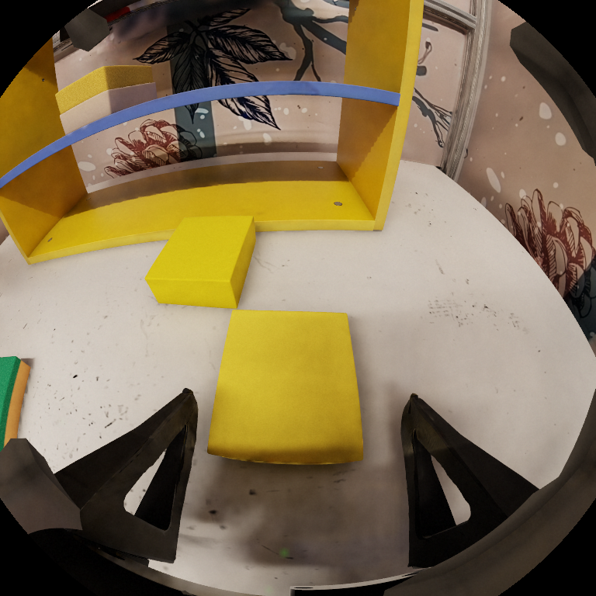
Is pixel (254, 206) farther from the camera than the yellow cleaning sponge at (265, 420), or is it the other way around?

The more distant is pixel (254, 206).

How far do you reckon pixel (294, 402) is from pixel (198, 549), in inches? Round it.

It's about 4 inches.

What is the depth value of pixel (500, 289), in inches? Round it.

8 inches.

Could you check which is nearer to the camera, pixel (105, 272) or pixel (294, 402)?

Pixel (294, 402) is closest.

Estimate the real-world distance between the yellow cleaning sponge at (265, 420) and pixel (105, 272). In inches, please. Round it.

~9 inches

